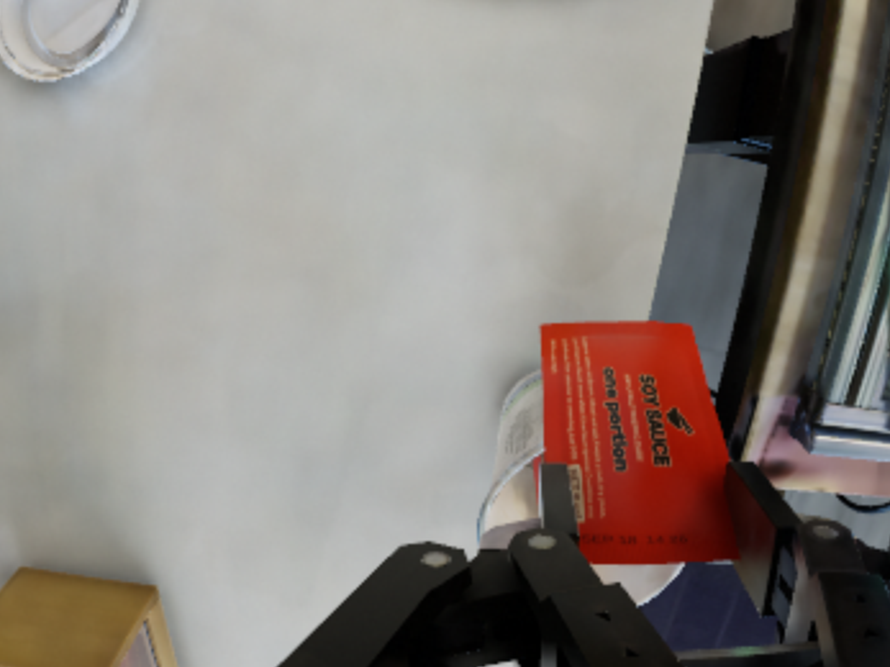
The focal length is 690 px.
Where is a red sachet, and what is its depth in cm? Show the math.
Position in the image: (650, 419)
Edges: (544, 447), (722, 437)
Size in pixels = sqrt((722 - 544)^2 + (447 - 437)^2) = 178 px
Real size ≈ 4.7 cm
Depth = focal length * real size / size in pixels = 690 * 4.7 / 178 = 18.2 cm
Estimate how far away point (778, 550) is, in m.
0.129
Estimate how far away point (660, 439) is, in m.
0.172
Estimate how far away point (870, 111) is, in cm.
38.4
